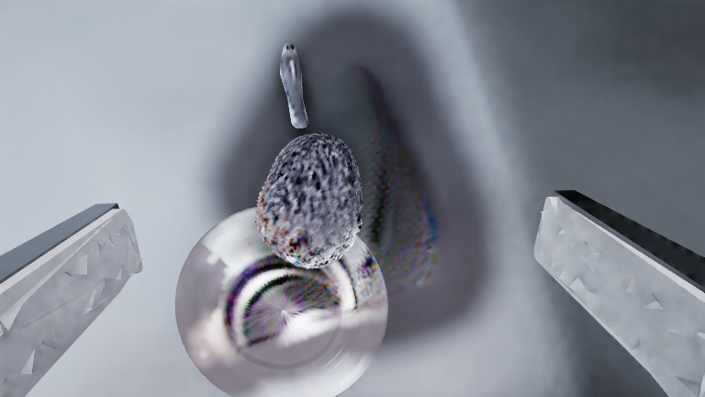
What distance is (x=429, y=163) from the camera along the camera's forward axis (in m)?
0.221

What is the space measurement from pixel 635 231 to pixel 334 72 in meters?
0.189

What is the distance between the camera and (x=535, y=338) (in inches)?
9.08

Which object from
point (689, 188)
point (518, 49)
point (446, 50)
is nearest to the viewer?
point (689, 188)

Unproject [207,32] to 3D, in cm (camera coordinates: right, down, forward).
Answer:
(-8.9, -10.2, 21.1)

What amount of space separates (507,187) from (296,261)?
13.7 centimetres

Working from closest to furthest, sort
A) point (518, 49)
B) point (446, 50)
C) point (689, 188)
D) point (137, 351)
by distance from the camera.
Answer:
point (689, 188) → point (518, 49) → point (446, 50) → point (137, 351)

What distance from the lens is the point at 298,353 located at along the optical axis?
23.2 centimetres

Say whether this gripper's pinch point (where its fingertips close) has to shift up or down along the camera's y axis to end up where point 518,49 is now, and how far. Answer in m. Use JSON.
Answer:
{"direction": "up", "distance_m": 0.078}

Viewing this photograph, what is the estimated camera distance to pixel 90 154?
0.712 feet

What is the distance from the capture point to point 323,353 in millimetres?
230

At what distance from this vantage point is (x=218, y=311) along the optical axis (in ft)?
0.741

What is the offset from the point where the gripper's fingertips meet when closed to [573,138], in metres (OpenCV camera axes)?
(0.097, -0.033, 0.074)

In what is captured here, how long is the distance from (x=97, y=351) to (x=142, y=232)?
88 mm

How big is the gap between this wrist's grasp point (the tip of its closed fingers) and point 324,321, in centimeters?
17.5

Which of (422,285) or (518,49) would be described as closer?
(518,49)

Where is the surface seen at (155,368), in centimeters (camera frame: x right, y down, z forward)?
(-13.3, 11.5, 23.2)

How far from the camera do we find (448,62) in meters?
0.211

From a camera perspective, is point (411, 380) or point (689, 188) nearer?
point (689, 188)

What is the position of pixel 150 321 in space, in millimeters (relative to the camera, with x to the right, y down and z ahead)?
(-135, 82, 228)

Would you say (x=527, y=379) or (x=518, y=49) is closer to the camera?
(x=518, y=49)

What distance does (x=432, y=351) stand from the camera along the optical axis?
23.4 centimetres

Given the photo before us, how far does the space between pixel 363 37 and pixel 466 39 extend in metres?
0.061

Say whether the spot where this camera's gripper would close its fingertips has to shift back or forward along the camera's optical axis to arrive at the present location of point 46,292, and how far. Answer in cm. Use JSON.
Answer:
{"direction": "back", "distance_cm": 2.2}

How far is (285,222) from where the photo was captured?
0.184 meters

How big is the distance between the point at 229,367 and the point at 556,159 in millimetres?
234

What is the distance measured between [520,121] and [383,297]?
134 mm
